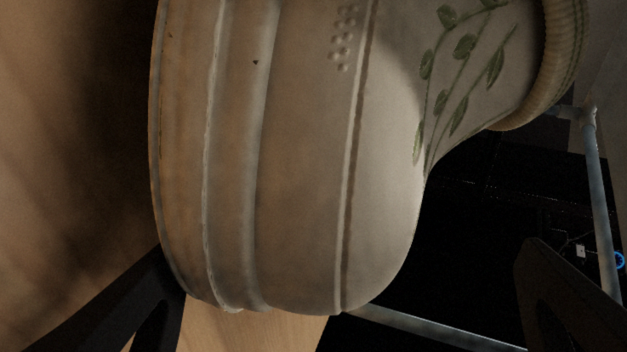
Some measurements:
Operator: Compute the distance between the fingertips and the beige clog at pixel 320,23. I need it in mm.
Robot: 58
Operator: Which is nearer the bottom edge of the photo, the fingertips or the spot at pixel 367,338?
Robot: the spot at pixel 367,338
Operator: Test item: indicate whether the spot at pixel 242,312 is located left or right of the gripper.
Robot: left
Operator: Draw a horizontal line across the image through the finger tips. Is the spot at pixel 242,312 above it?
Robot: no
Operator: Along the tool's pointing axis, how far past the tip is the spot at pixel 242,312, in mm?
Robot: 41
